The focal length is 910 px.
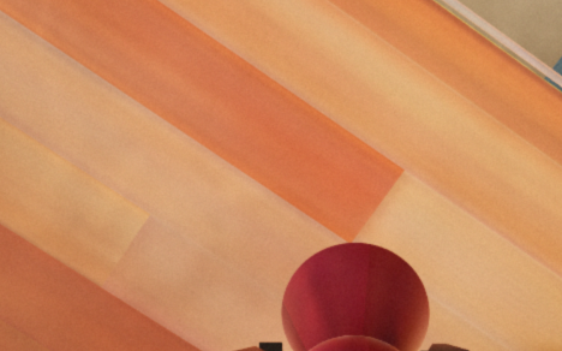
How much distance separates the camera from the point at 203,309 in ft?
1.013

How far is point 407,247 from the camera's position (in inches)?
11.71

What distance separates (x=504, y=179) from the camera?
289mm

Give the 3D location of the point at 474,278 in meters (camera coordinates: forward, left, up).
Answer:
(0.298, -0.064, -0.034)

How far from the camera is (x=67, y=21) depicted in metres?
0.289

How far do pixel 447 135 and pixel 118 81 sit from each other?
105mm

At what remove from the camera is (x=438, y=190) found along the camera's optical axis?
0.958 ft

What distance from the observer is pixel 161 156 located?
29.7cm

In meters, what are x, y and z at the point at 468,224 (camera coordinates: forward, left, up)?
(0.294, -0.061, -0.016)

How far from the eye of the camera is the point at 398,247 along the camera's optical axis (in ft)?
0.977

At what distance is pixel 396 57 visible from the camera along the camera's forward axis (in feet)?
0.928

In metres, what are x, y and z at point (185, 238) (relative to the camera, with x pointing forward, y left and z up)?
(0.303, 0.031, -0.021)

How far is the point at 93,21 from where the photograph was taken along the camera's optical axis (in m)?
0.289
